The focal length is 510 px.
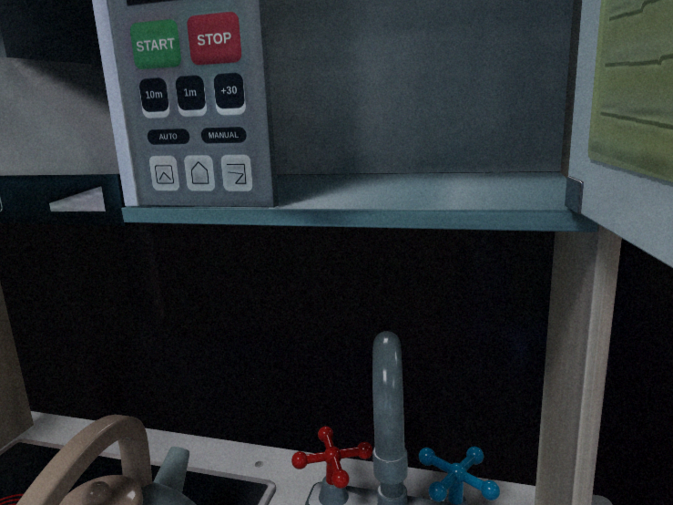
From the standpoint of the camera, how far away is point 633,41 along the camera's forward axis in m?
0.156

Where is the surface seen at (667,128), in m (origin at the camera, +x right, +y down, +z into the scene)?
(0.088, -0.033, 0.137)

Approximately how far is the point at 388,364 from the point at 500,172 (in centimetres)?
14.6

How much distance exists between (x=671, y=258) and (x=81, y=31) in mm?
384

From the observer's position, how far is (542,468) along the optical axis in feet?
1.174

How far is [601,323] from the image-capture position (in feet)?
0.742

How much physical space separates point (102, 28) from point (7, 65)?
0.315ft

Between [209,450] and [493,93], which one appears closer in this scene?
[493,93]

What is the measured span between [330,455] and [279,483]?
0.089m

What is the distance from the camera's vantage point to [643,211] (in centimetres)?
15.3

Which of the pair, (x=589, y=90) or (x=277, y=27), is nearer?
(x=589, y=90)

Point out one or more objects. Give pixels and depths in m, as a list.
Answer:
- blue faucet handle (487, 488): 0.328 m
- red faucet handle (327, 456): 0.367 m
- blue green teapot (161, 491): 0.316 m
- faucet spout (393, 429): 0.281 m

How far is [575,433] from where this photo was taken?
0.821 ft

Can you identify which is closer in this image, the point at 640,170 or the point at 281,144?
the point at 640,170

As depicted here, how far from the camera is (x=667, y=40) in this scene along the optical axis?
0.136 metres

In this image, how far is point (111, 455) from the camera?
18.40 inches

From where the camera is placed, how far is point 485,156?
1.086 feet

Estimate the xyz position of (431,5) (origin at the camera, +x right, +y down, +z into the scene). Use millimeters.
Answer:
(58, -152, 315)
